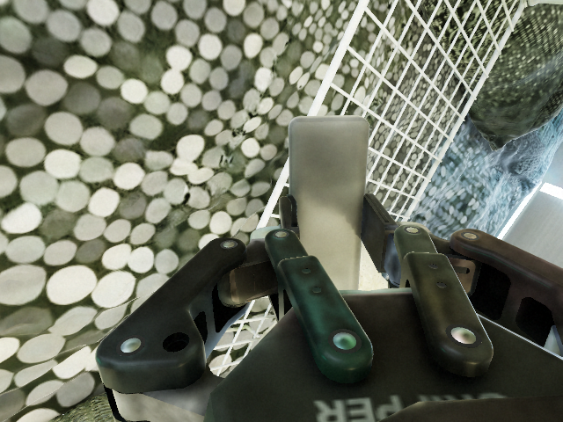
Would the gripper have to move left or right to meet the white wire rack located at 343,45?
Right
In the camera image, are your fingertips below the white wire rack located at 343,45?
Yes
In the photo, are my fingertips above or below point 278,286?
Above
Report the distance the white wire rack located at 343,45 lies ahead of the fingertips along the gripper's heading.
4.6 inches
